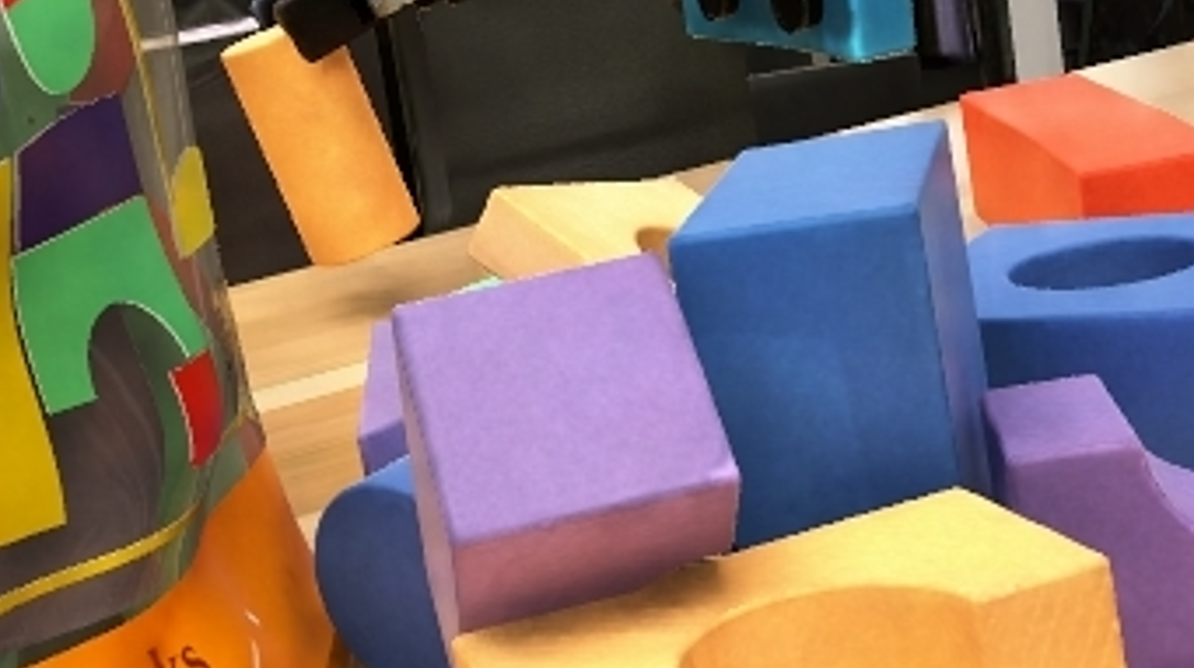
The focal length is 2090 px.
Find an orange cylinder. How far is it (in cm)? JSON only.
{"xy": [295, 120], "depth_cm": 65.3}
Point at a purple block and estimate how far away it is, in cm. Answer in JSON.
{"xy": [611, 389], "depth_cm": 26.5}
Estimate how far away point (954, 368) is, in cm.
31.1
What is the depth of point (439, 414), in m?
0.26
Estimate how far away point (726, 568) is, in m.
0.28
